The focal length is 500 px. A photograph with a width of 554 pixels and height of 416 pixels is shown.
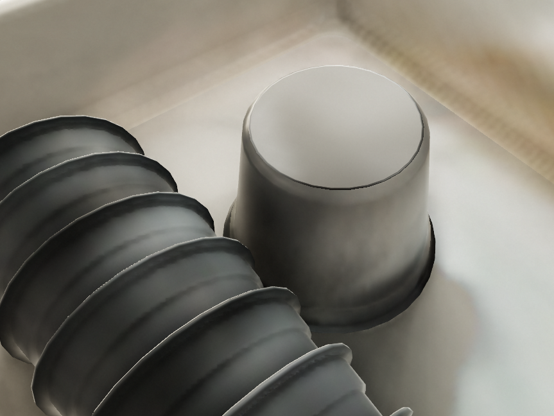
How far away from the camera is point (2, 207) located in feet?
0.320

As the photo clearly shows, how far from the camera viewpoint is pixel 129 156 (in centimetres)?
11.1

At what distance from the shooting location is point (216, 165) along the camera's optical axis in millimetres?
162

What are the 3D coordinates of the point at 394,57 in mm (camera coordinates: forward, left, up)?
(189, -45, 58)

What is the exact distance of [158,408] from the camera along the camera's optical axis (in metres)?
0.076

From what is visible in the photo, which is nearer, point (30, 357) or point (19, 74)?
point (30, 357)

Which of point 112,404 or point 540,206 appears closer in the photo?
point 112,404

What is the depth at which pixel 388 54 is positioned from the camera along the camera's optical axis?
191 mm

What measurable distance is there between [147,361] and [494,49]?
0.478 feet

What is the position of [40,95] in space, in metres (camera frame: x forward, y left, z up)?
(0.160, 0.075, 0.036)

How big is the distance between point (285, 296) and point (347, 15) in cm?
14.6

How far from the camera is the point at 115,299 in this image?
0.085 metres

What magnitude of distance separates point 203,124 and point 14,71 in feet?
0.193

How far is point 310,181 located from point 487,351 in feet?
0.214

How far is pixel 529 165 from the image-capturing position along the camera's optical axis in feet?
0.512

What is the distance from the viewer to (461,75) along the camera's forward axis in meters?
0.173

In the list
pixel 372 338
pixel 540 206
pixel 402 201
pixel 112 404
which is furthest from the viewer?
pixel 540 206
